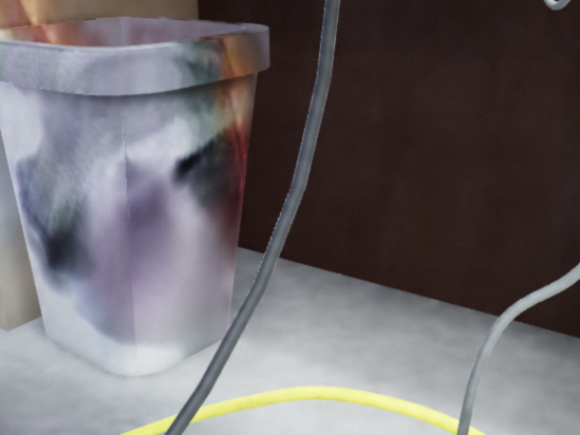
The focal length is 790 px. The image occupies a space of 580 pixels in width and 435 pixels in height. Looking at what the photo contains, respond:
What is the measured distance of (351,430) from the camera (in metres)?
0.816

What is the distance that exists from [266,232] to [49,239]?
16.54 inches

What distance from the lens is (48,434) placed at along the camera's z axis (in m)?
0.813

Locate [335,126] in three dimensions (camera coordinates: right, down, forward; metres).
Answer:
(0.064, -0.129, 1.118)

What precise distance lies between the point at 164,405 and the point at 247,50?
1.296ft

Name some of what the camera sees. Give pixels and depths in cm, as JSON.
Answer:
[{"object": "waste bin", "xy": [158, 131], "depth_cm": 79.2}]

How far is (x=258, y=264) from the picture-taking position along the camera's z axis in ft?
4.030

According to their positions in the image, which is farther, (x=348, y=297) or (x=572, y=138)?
(x=348, y=297)

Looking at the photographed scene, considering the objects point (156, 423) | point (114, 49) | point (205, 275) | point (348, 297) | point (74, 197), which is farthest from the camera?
point (348, 297)

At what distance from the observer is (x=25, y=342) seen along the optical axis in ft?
3.279

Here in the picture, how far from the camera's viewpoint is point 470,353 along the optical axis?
962mm

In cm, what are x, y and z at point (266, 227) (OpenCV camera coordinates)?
(-3.7, 1.6, 124.9)

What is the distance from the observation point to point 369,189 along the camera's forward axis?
111.5 cm

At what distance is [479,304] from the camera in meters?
1.064

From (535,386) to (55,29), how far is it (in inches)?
28.04

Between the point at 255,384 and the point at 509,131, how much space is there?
1.419 ft

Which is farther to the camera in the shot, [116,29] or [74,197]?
[116,29]

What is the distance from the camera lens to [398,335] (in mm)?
1007
